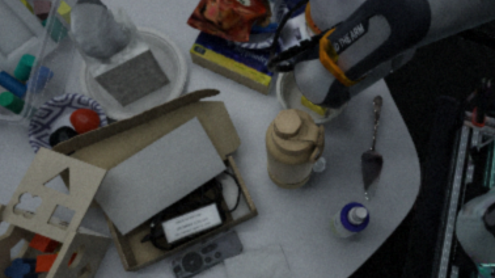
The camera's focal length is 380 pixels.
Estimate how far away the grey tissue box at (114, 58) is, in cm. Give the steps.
True span ≈ 11.3 cm
Edges: (91, 73), (145, 41)
Span in the image = sqrt((145 - 91)^2 + (73 - 41)^2) = 63 px
Distance from the camera = focal length * true span / span in the image = 380 * 11.3 / 63 = 68.2 cm
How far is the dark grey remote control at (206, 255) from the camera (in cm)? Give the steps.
True span ≈ 13.9 cm
Edges: (173, 272), (239, 239)
Span in the image = sqrt((239 - 173)^2 + (272 - 239)^2) = 74 px
Distance from the camera = focal length * true span / span in the image = 380 * 13.9 / 74 = 71.4 cm
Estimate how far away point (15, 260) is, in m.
0.671
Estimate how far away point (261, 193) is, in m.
0.781
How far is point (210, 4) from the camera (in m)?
0.745
